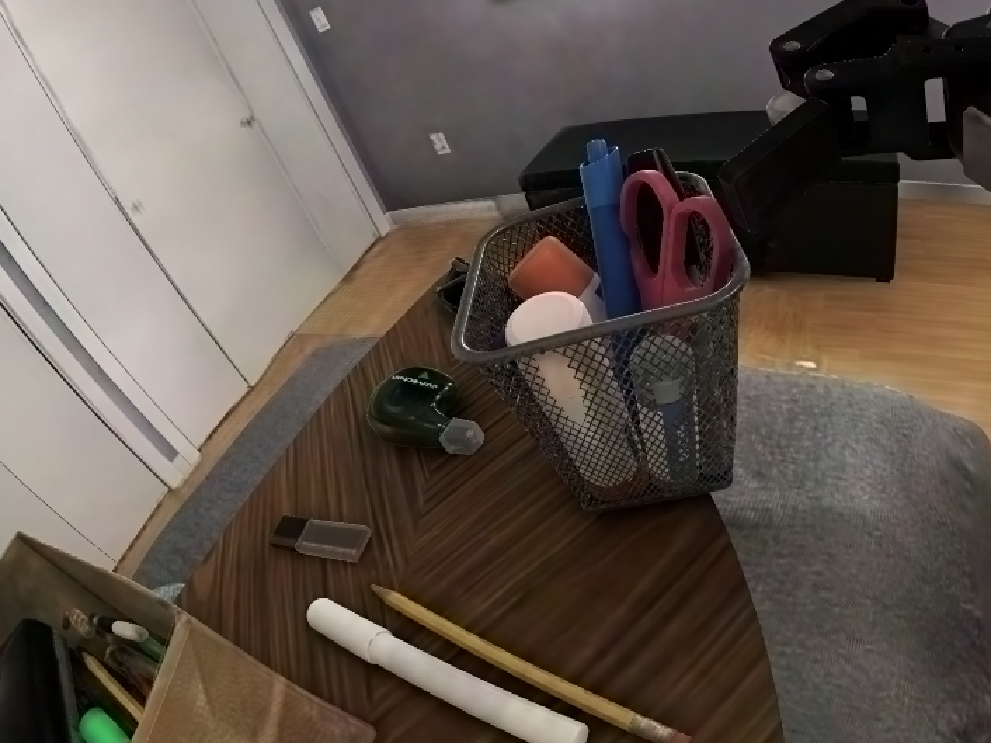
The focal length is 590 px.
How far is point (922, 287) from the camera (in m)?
1.438
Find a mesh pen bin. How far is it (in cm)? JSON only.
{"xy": [653, 492], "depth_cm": 24.2}
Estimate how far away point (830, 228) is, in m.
1.474
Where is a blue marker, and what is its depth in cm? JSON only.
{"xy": [616, 304], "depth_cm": 22.2}
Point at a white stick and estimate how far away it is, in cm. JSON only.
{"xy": [569, 732], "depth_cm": 18.0}
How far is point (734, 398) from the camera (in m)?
0.200
